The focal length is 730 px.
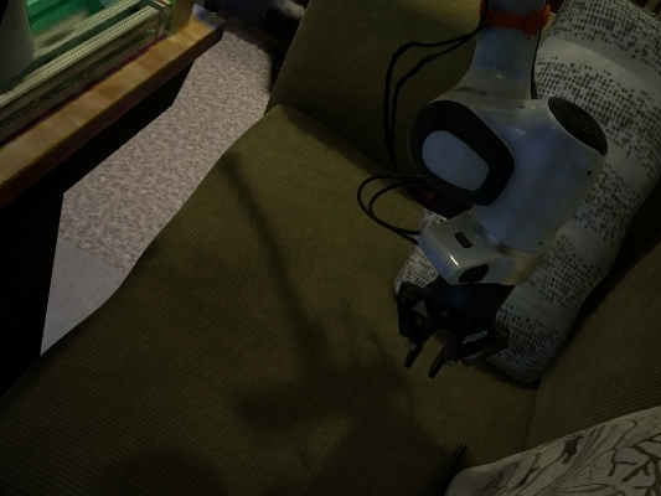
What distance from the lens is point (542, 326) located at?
3.376 feet

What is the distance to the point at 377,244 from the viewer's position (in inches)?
45.53

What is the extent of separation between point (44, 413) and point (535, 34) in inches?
24.87

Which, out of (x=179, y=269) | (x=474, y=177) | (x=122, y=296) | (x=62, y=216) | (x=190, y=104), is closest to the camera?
(x=474, y=177)

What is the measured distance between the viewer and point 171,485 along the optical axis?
0.751 meters

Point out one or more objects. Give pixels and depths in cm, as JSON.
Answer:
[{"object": "pen", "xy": [432, 487], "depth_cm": 88.2}]

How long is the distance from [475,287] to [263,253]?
390 millimetres

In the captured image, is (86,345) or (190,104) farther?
(190,104)

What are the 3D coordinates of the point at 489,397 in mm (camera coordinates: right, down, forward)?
(226, 213, 1034)

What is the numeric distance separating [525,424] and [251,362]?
398 mm

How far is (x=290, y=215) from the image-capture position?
3.681 ft

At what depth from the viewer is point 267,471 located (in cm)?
83.0

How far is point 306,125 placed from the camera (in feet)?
4.254

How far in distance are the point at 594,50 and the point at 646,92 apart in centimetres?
9.9

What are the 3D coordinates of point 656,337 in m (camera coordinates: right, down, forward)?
(0.409, 0.113, 0.908)

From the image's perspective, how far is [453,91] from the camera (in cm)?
71.1

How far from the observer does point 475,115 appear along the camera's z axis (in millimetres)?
671

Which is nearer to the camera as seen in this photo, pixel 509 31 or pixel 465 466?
pixel 509 31
